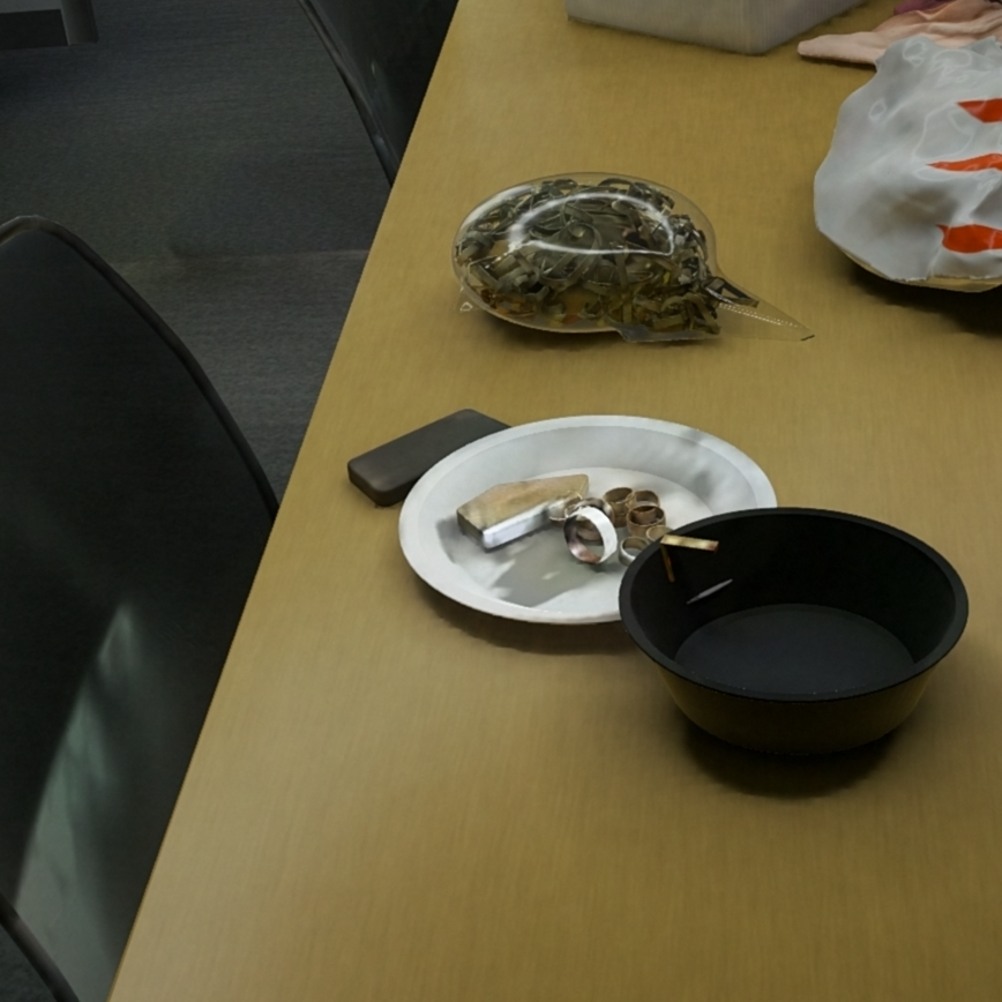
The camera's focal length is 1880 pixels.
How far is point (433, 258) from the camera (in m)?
1.55
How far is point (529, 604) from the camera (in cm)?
112.0
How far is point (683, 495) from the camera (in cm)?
119.4
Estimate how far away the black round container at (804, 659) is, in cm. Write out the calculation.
Physical size ≈ 16.8 cm
Opposite edges: (626, 630), (963, 630)
Size in the image = 963 − 626 = 337 px
Distance = focal length × physical size / size in the image = 1880 × 16.8 / 337 = 93.7 cm
